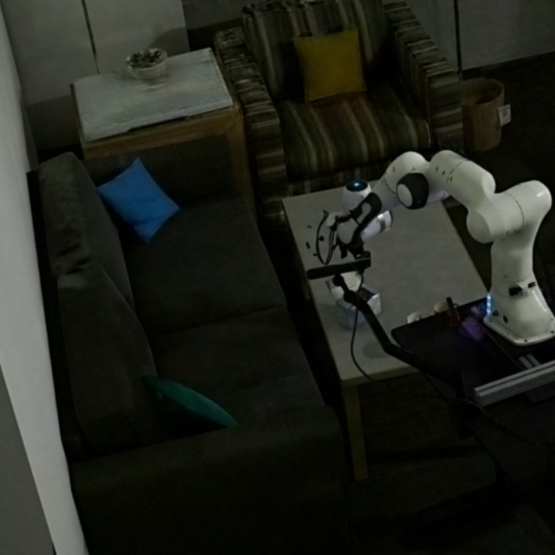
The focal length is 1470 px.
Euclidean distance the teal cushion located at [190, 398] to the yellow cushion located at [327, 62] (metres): 2.2
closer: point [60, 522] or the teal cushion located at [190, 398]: point [60, 522]
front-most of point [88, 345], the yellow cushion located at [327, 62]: point [88, 345]
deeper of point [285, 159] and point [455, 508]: point [285, 159]
